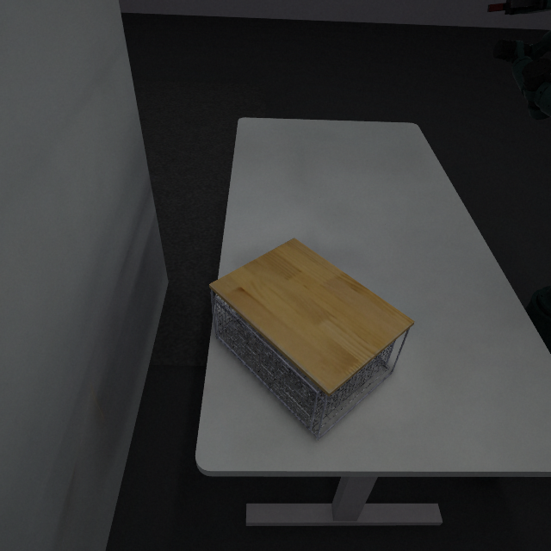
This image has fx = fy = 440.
Find the depth of the spot at pixel [302, 345].
(a) 1.644 m
(b) 0.853 m
(c) 0.442 m
Answer: b
depth from camera for the spot at pixel [324, 338]
(a) 0.506 m
(b) 0.867 m
Answer: b
camera to the spot at pixel [262, 318] distance pls
(a) 0.509 m
(b) 2.804 m
(c) 1.587 m
(d) 0.898 m
Answer: d
How far into the scene is the spot at pixel [516, 64], counting from the camera?
(a) 1.419 m
(b) 0.718 m
Answer: a
is the spot at pixel [316, 275] closer than 2 m to the camera
(a) Yes
(b) No
Answer: a
Tell me the distance between the camera and the spot at pixel [325, 281].
(a) 0.291 m
(b) 0.535 m
(c) 0.158 m
(d) 0.986 m
Answer: d
distance from camera to the spot at pixel [300, 356]?
(a) 1.769 m
(b) 0.833 m
(c) 0.392 m
Answer: b
Tell me the distance between the spot at pixel [324, 338] and the spot at pixel [262, 318].
(a) 0.132 m
(b) 0.074 m
(c) 0.236 m
Answer: a
